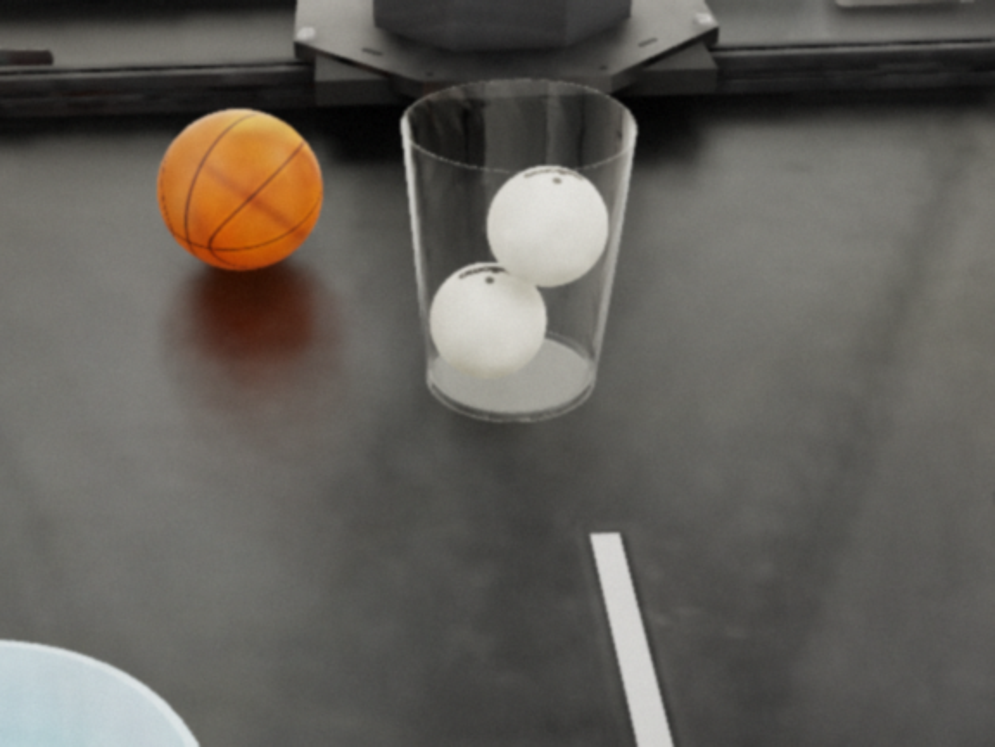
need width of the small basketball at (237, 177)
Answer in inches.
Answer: around 2.5 in
